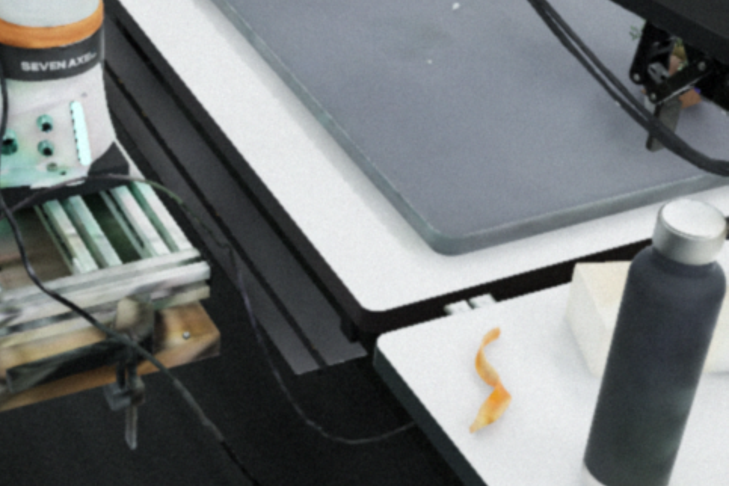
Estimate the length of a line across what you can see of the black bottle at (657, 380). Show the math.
True size: about 7.0 cm
Edges: (605, 367), (697, 390)
Apparent size = sqrt((697 - 605)^2 + (390 - 367)^2) = 95 px
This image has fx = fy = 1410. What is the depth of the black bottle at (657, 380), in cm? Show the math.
Depth = focal length * true size / apparent size = 1410 * 7.0 / 95 = 103.9 cm
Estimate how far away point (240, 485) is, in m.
2.11
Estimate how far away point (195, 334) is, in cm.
137.0
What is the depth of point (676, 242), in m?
1.00
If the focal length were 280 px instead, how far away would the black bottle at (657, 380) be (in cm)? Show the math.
Depth = focal length * true size / apparent size = 280 * 7.0 / 95 = 20.6 cm
